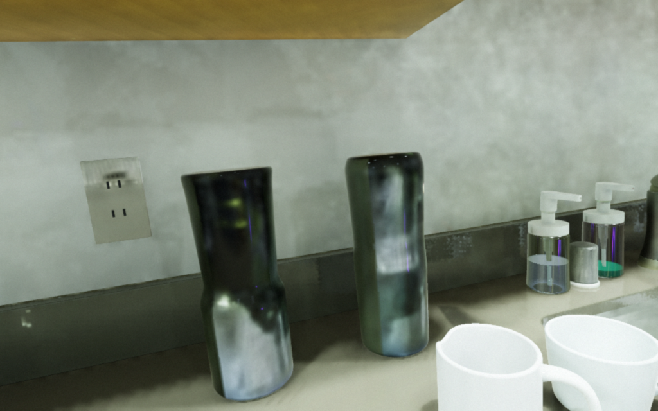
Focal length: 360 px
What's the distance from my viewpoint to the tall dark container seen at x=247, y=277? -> Roughly 38.5cm from the viewpoint.
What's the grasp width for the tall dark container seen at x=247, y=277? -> Just about 8.7cm.
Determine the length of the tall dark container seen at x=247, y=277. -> Roughly 25.3cm at its longest.
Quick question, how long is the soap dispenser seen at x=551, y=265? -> Somewhere around 9.6cm.
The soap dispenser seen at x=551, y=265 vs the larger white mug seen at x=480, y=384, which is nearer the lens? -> The larger white mug, I think.
